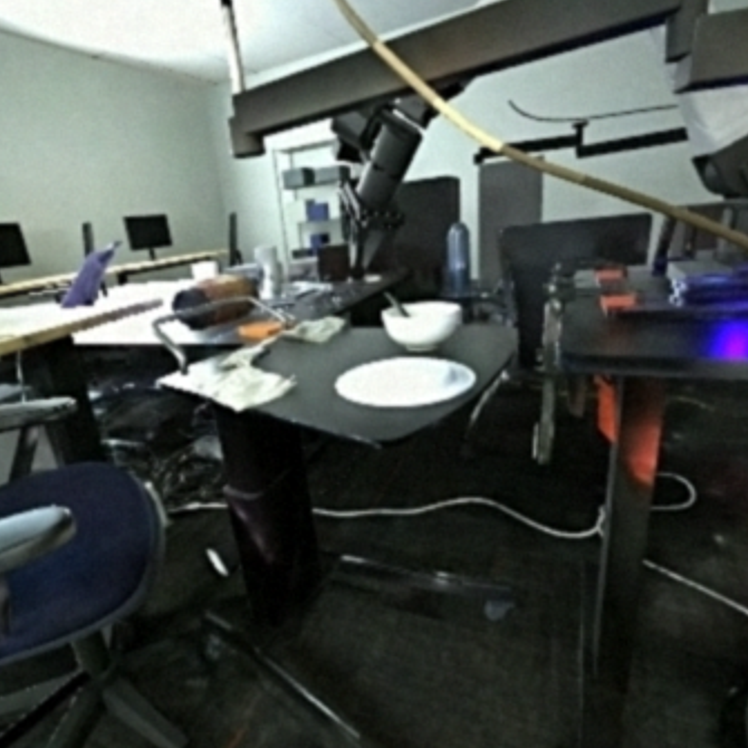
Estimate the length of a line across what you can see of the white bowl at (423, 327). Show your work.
Real span ≈ 11.4 cm
Opposite edges: (386, 325), (457, 325)
Span in pixels = 457 − 386 = 71 px
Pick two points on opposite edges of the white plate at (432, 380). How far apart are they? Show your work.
Real span ≈ 19.1 cm
Opposite edges: (337, 381), (475, 381)
Span in pixels = 475 − 337 = 138 px
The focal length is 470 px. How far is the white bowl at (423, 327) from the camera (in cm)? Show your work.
Depth = focal length × real span / span in pixels = 470 × 11.4 / 71 = 75.5 cm
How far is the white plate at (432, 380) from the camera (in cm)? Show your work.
Depth = focal length × real span / span in pixels = 470 × 19.1 / 138 = 65.1 cm
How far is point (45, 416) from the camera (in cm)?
96.0
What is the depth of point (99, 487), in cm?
86.7
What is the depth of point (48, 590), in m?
0.615
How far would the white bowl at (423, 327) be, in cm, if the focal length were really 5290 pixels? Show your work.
Depth = focal length × real span / span in pixels = 5290 × 11.4 / 71 = 849.4 cm
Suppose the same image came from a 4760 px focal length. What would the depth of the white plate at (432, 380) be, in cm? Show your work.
Depth = focal length × real span / span in pixels = 4760 × 19.1 / 138 = 658.8 cm
